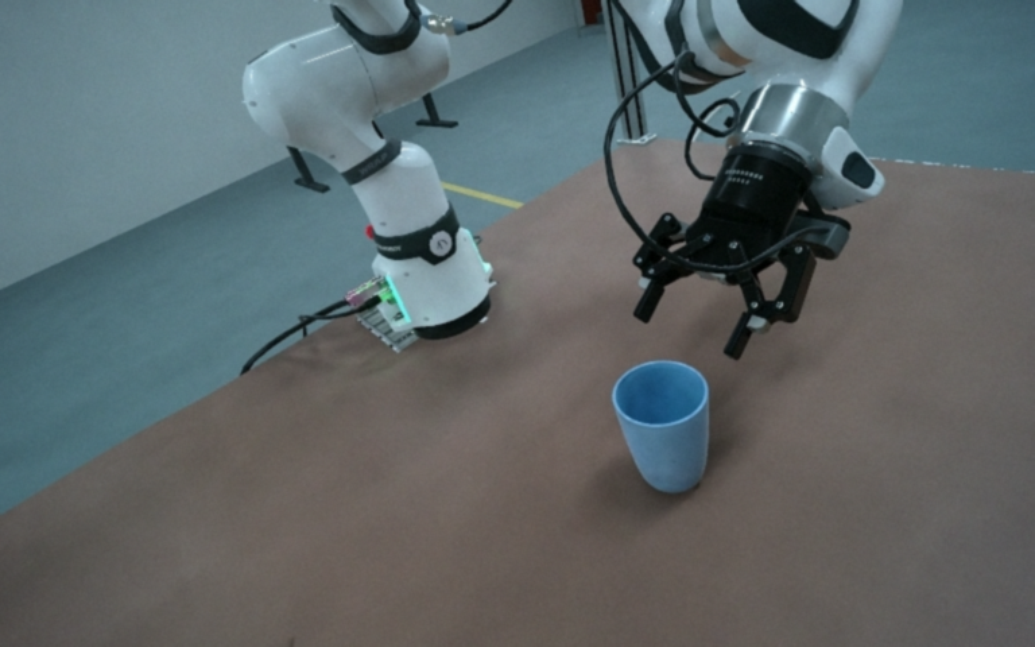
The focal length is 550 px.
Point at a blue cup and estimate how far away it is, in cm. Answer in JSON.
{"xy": [662, 450], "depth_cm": 45.4}
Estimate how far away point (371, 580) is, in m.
0.519
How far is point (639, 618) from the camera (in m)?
0.426
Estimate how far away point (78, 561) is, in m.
0.648
